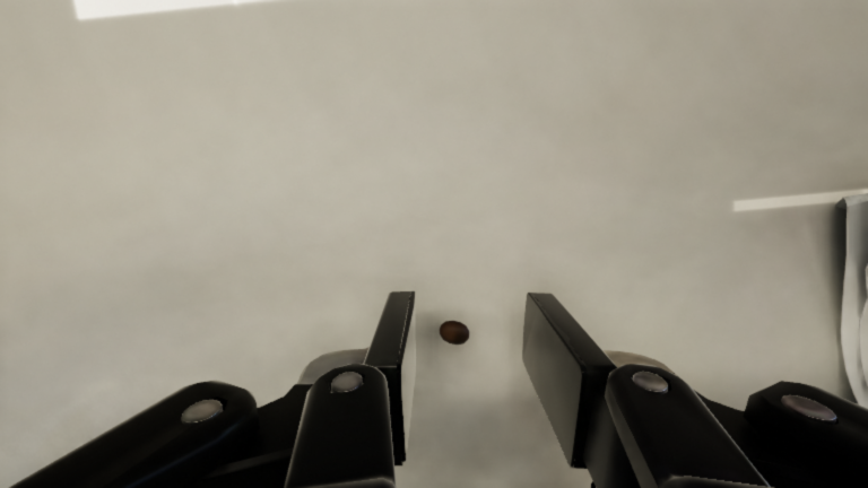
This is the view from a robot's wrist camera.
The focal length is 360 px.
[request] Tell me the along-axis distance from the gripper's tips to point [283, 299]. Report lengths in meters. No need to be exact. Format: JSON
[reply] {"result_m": 0.02}
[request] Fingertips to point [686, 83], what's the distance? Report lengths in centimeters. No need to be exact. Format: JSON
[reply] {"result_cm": 10}
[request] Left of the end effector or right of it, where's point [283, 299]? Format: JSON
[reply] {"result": "left"}
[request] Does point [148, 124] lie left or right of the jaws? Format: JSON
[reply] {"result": "left"}
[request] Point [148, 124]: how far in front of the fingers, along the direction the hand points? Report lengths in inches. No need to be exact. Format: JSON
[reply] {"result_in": 1}
